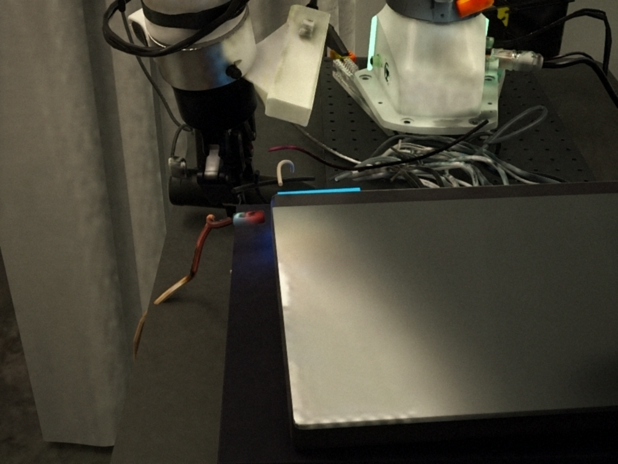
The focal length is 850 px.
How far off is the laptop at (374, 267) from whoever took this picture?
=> That's 602 mm.
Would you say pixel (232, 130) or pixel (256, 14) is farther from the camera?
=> I'd go with pixel (256, 14).
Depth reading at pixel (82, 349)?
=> Its depth is about 1723 mm.
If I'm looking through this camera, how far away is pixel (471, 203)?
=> Depth: 678 mm.
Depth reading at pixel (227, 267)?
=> That's 837 mm.
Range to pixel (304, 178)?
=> 805 mm, roughly.
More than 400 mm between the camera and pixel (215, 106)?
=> yes
